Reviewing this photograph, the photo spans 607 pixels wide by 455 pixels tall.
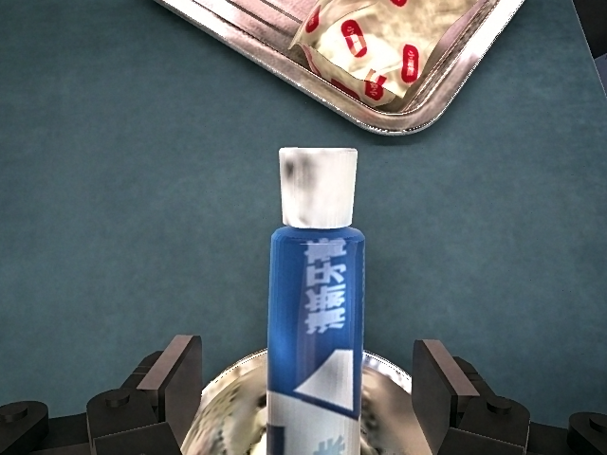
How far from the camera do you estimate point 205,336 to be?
0.254 metres

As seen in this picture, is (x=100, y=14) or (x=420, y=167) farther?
(x=100, y=14)

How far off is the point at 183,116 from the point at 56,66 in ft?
0.298

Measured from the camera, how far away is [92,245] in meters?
0.270

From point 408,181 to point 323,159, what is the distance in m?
0.129

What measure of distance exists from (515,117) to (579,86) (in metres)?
0.048

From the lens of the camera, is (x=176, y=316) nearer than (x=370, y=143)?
Yes

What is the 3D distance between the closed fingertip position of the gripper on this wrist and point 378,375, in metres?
0.074

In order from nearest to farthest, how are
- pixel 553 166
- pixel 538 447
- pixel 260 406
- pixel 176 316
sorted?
pixel 538 447
pixel 260 406
pixel 176 316
pixel 553 166

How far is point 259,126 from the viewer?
0.294m

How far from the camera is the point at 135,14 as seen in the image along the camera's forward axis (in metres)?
0.322

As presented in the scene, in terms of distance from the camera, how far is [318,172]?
16.6 centimetres

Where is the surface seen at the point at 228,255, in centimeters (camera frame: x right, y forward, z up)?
(-4.1, 26.8, -1.5)

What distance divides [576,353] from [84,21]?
13.94 inches

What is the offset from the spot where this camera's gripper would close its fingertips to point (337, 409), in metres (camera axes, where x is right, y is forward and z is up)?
(0.012, 0.034, -0.025)

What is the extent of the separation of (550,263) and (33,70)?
33.0 cm

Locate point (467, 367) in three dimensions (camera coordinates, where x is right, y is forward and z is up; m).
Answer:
(0.045, 0.134, -0.038)

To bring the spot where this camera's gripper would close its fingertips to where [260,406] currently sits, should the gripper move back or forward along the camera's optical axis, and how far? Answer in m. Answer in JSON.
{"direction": "forward", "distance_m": 0.089}

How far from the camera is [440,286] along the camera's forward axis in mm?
262

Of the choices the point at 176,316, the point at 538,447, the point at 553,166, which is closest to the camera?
the point at 538,447

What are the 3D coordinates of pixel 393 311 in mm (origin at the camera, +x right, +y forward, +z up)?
(47, 258, -44)

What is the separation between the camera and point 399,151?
0.288m

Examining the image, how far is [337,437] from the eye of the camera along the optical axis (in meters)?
0.183

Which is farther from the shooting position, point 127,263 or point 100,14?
point 100,14

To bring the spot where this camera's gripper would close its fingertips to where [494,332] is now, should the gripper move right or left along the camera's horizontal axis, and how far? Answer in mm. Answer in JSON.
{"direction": "right", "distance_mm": 98}

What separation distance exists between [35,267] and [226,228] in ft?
0.346

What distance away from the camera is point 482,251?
0.268 meters
